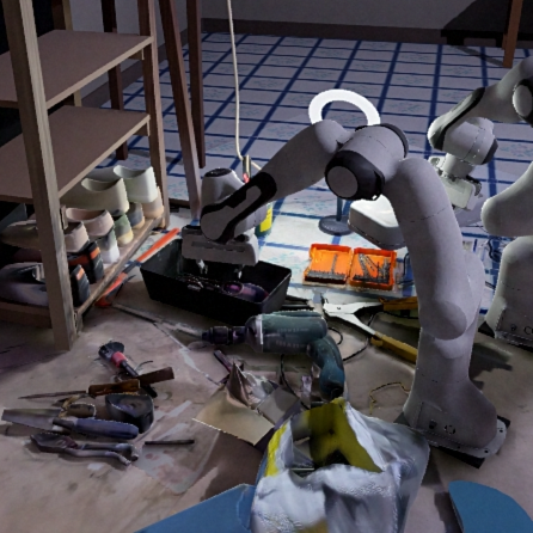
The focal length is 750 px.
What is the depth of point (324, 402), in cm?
176.2
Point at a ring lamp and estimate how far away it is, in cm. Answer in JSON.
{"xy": [359, 100], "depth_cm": 226.5}
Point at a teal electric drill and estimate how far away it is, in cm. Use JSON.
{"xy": [280, 339], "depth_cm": 187.2}
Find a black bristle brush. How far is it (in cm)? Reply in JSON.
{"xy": [114, 349], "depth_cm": 191.1}
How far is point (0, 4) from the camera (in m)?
2.039
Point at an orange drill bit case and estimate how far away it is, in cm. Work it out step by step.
Location: (318, 267)
Edges: (312, 261), (392, 271)
Apparent span = sqrt((392 - 312)^2 + (271 - 261)^2) = 81 px
Real span ≈ 25.1 cm
Distance = focal length * real span / apparent span = 750 * 25.1 / 81 = 232.4 cm
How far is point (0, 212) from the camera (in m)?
2.102
